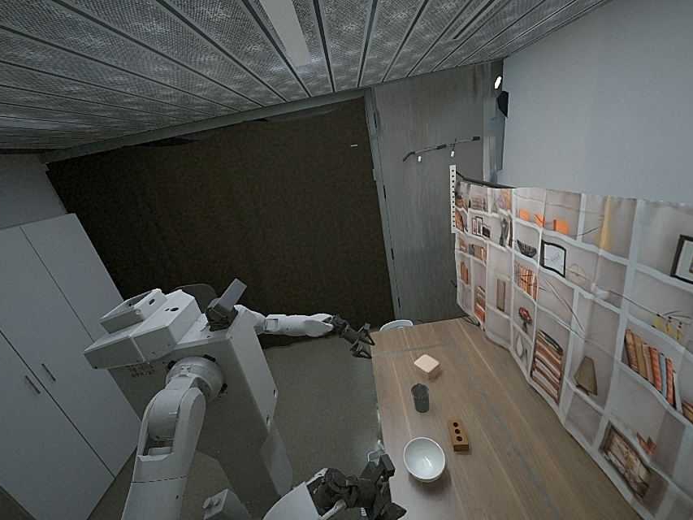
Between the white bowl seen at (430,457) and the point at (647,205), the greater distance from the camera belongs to the white bowl seen at (430,457).
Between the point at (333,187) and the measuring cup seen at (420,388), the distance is 6.3 feet.
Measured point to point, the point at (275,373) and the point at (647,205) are 9.7 feet apart.
